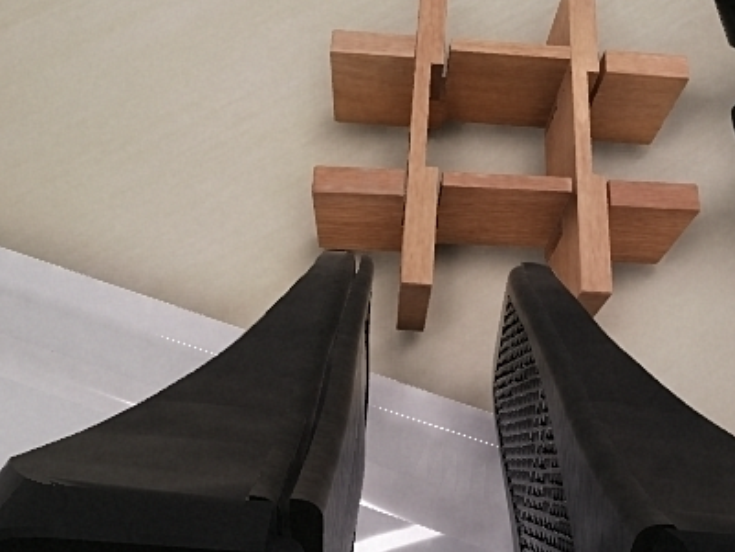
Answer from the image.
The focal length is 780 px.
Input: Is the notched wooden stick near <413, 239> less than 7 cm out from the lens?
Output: No.
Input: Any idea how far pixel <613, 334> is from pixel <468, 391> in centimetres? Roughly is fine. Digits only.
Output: 3
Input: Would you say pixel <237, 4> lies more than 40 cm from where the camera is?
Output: No.
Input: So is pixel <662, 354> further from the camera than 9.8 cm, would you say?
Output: Yes.
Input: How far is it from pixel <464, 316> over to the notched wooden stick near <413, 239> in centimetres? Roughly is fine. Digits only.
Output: 3
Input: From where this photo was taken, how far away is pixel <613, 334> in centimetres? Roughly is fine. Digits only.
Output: 16
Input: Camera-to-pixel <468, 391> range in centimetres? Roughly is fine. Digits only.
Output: 16
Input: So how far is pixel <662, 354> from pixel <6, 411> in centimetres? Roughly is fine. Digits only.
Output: 13
